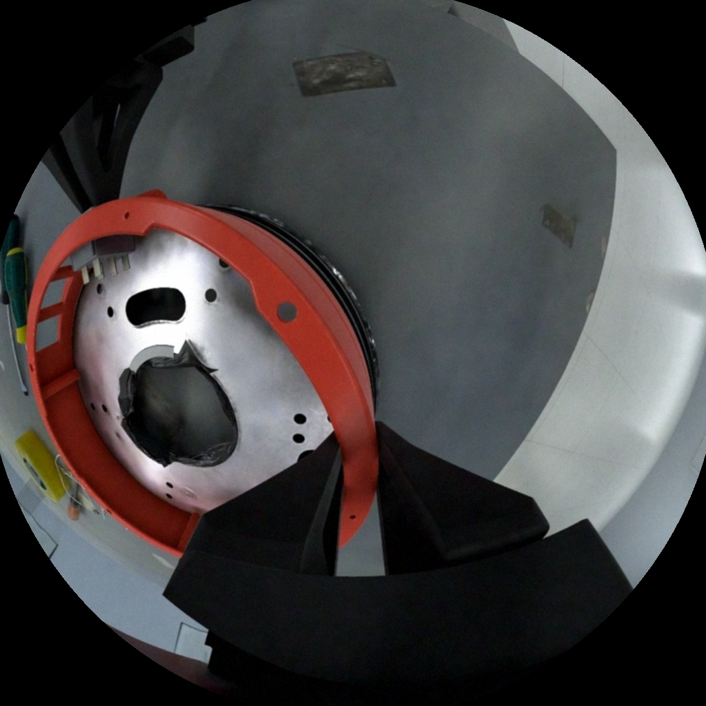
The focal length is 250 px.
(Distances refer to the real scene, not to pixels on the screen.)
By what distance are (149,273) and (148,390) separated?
0.105m

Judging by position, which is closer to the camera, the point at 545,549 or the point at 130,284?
the point at 545,549

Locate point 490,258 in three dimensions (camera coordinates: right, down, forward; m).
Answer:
(0.087, -0.059, 0.136)

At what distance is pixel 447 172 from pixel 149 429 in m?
0.293

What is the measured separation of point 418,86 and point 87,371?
29.0 cm

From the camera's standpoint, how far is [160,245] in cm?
9.0

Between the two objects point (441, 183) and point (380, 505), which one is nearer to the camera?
point (380, 505)

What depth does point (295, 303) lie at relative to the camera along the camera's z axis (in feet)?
0.210

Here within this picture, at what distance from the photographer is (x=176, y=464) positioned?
0.130m

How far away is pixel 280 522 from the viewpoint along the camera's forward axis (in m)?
0.033

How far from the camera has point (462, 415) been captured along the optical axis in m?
0.173

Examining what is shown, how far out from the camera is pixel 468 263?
13.6cm

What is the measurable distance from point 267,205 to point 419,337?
11.8cm

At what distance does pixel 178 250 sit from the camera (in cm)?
9.2

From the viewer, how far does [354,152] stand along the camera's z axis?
11.1cm

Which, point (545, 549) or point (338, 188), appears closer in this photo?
point (545, 549)

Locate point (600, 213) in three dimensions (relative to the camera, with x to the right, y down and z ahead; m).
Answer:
(0.221, -0.125, 0.122)
